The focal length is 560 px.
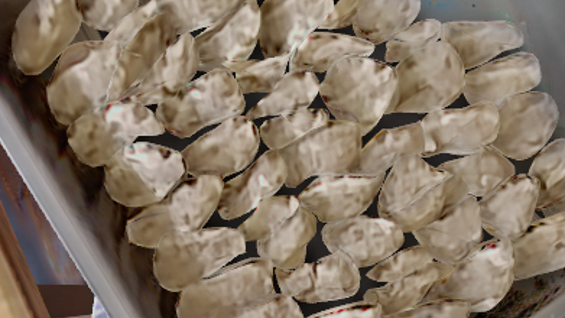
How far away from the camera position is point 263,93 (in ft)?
1.24

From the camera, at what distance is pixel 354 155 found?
0.34 meters

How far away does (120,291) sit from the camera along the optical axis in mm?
313

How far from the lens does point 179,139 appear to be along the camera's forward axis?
1.229ft

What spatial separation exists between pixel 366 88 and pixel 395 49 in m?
0.04

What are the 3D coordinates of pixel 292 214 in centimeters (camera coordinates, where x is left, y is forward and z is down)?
(-0.6, 32.8, 3.2)

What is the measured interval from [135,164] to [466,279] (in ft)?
0.67

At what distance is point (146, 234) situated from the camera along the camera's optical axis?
348mm

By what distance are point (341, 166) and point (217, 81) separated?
86mm

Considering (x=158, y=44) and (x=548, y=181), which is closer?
(x=548, y=181)

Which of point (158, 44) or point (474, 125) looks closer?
point (474, 125)

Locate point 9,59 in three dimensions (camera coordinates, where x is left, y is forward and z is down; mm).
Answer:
(156, 367, -56)

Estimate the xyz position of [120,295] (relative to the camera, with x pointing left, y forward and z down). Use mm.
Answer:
(84, 311, 73)

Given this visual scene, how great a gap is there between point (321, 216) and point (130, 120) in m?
0.12

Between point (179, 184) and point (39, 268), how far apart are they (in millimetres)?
795

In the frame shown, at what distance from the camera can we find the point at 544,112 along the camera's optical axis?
33.4 centimetres

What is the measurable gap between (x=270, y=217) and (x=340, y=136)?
0.204ft

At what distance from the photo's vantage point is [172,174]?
327 millimetres

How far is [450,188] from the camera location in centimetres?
32.5

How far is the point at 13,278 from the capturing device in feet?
1.66
